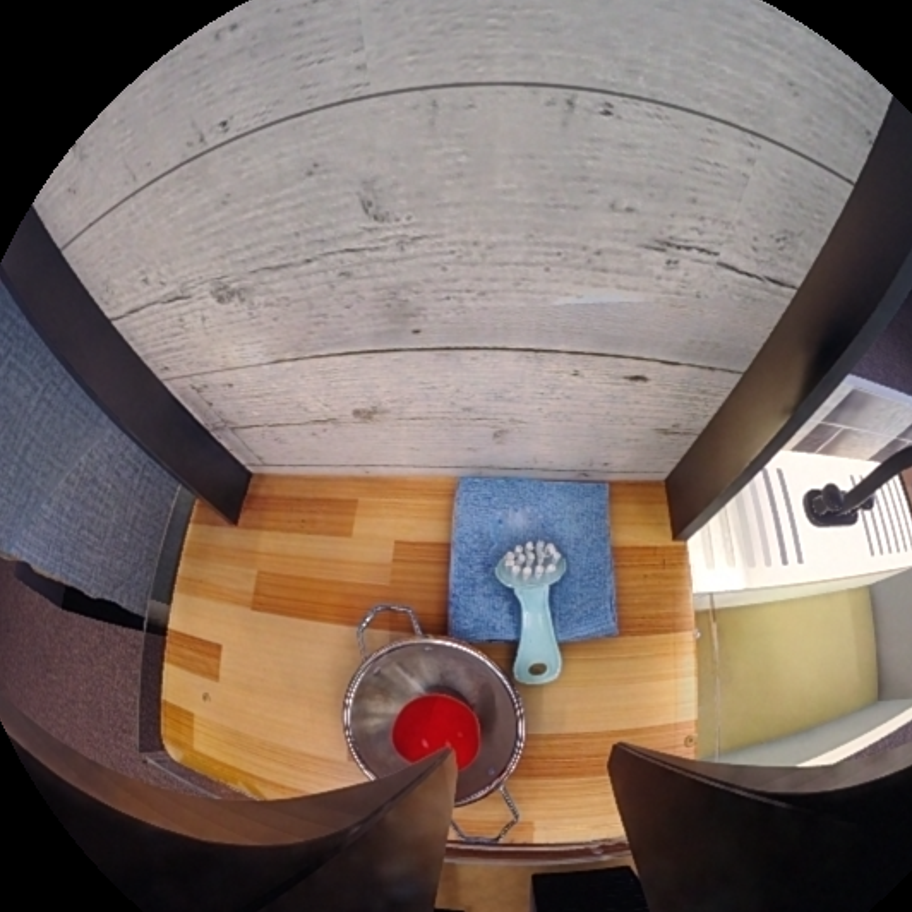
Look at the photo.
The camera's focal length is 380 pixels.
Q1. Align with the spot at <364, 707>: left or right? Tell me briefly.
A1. My answer: left.

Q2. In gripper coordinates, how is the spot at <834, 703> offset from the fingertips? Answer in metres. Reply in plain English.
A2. Approximately 0.35 meters to the right, 0.19 meters down and 0.13 meters forward.

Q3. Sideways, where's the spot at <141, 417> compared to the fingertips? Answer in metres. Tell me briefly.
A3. Best guess: 0.21 meters to the left.

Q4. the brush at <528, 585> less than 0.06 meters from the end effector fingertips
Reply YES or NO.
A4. NO.

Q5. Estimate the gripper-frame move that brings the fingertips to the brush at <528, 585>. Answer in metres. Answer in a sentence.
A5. The gripper should go 0.01 meters to the right, 0.01 meters down and 0.12 meters forward.

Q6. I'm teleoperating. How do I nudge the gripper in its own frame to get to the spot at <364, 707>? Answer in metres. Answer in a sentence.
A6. Move 0.09 meters to the left, 0.07 meters down and 0.08 meters forward.

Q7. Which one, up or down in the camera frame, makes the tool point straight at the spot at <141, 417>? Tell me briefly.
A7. Shift up, then it points at the spot at <141, 417>.

